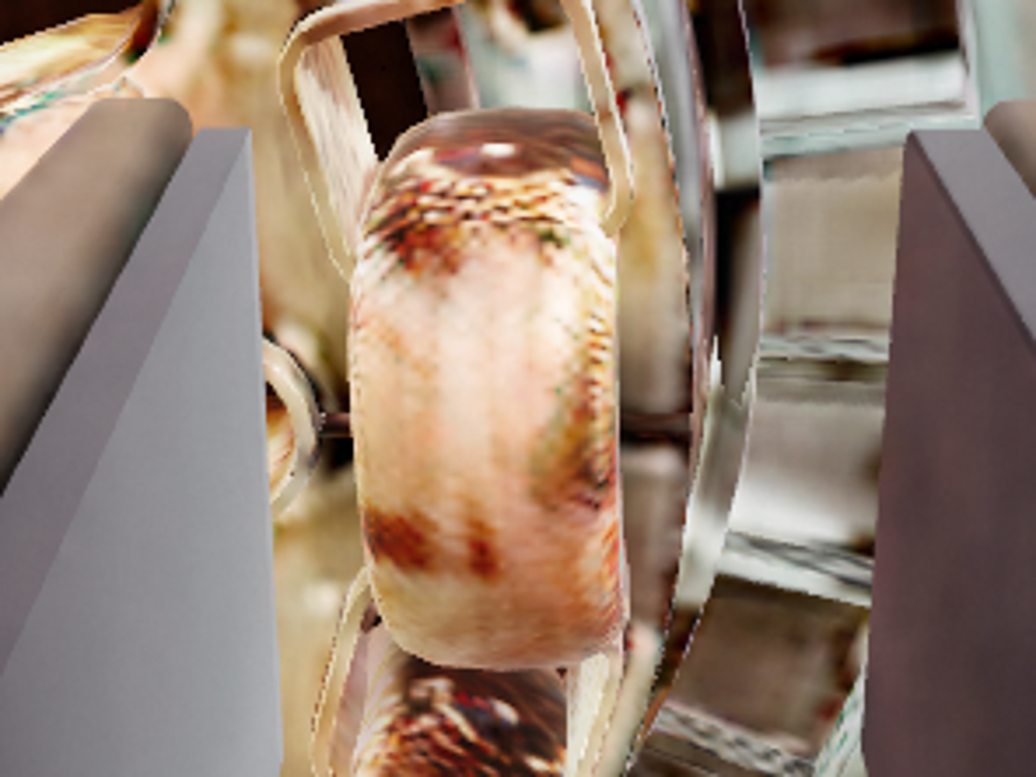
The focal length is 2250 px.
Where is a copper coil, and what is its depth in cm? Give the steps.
Position in the image: (456, 250)
Edges: (477, 109), (495, 668)
Apparent span = √((495 − 477)² + (668 − 109)²) = 559 px
Actual span ≈ 2.9 cm
Distance = focal length × actual span ÷ apparent span = 2250 × 2.9 ÷ 559 = 11.7 cm
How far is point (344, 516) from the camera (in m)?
0.117
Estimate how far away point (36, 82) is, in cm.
10.8
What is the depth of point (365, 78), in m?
0.175
